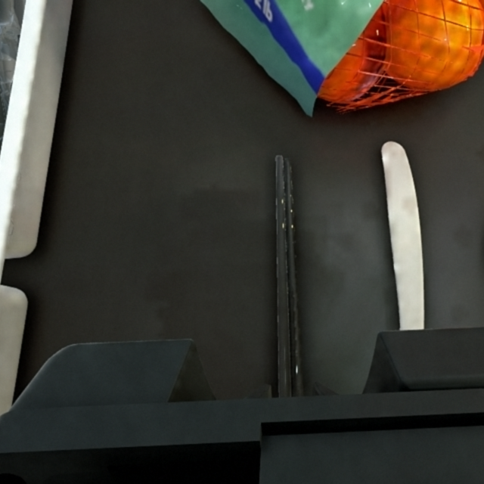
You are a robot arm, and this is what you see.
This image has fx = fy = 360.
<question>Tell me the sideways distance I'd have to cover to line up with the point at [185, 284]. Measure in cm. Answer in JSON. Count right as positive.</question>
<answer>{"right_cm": -5.6}</answer>
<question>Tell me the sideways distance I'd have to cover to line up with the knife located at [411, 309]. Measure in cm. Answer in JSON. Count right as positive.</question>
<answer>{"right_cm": 6.3}</answer>
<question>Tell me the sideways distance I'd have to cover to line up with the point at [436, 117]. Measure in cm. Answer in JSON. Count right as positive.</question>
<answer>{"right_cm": 8.7}</answer>
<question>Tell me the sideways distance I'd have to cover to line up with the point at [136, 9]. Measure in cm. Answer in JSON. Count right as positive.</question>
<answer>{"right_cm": -9.0}</answer>
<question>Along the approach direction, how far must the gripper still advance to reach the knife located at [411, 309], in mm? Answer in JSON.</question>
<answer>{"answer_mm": 40}</answer>
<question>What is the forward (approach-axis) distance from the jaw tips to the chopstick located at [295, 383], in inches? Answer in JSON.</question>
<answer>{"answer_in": 0.8}</answer>
